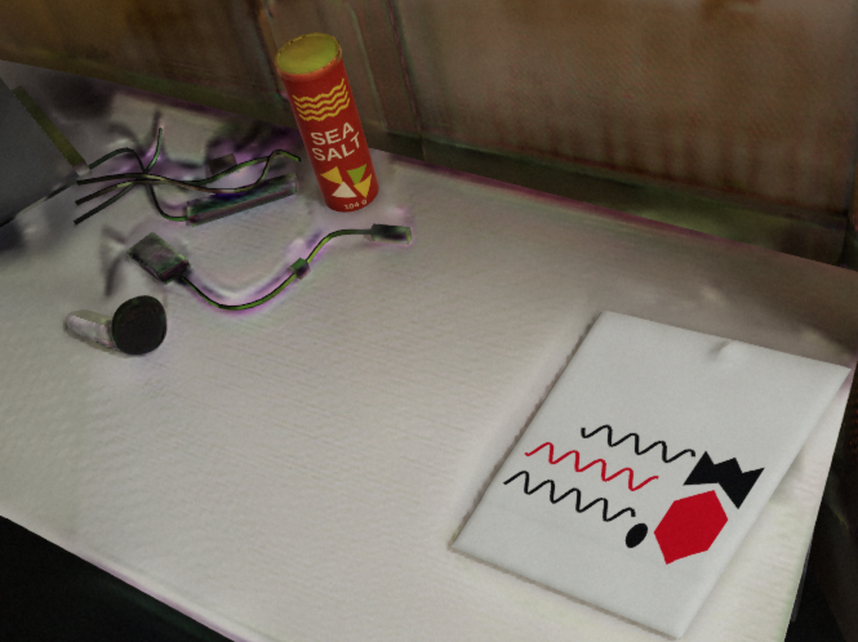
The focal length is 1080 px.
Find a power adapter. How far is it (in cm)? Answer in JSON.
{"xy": [161, 266], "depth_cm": 125.2}
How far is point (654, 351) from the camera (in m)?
1.03
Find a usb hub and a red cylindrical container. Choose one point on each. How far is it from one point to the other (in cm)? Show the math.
Usb hub: pixel (218, 206), depth ~ 130.4 cm
Red cylindrical container: pixel (346, 187), depth ~ 124.1 cm
Difference in the image plane ~ 15.7 cm
Depth difference = 130.4 - 124.1 = 6.3 cm
Total distance = sqrt(difference in the image plane**2 + depth difference**2) = sqrt(15.7**2 + 6.3**2) = 16.9 cm
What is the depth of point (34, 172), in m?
1.33
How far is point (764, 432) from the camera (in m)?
0.95
